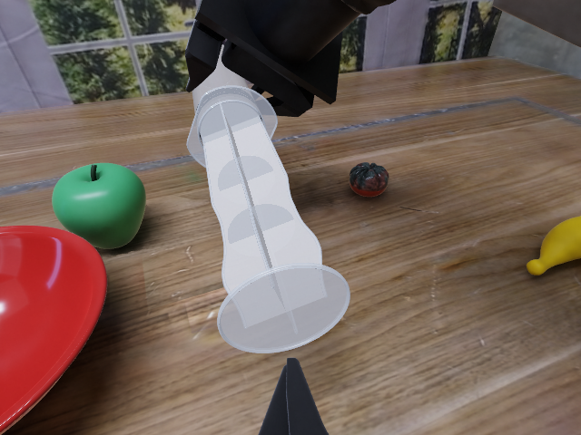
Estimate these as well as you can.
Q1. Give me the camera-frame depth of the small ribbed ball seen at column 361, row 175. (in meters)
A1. 0.357 meters, roughly.

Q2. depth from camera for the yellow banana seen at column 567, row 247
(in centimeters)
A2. That's 27.5 centimeters.

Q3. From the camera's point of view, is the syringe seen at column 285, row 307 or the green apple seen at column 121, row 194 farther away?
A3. My answer is the green apple.

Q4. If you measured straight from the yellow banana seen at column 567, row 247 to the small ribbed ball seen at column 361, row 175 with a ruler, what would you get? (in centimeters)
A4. I'd say 17.8 centimeters.

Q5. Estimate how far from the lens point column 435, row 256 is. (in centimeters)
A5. Estimated at 30.0 centimeters.

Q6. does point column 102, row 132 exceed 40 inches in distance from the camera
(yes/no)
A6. No

